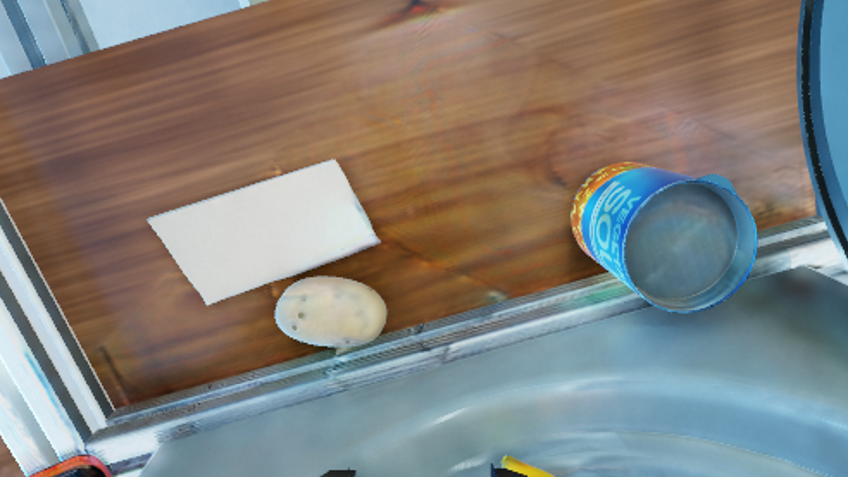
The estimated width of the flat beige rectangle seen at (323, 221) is 57 millimetres.
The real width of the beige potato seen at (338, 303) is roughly 39 millimetres.
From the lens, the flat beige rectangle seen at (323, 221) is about 315 millimetres away.
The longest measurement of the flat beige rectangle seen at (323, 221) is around 112 millimetres.
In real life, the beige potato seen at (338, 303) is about 62 millimetres long.
